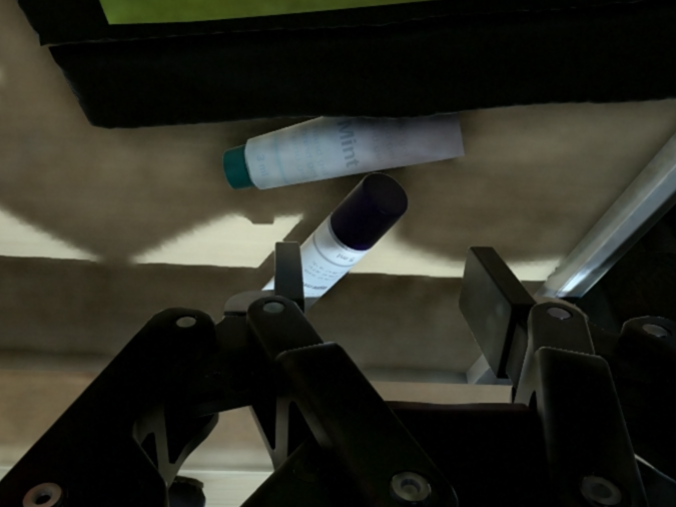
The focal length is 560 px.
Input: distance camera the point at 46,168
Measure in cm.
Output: Estimated at 18.2 centimetres.
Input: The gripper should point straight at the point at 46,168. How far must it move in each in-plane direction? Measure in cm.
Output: Shift it 10.6 centimetres to the left and 2.5 centimetres up.
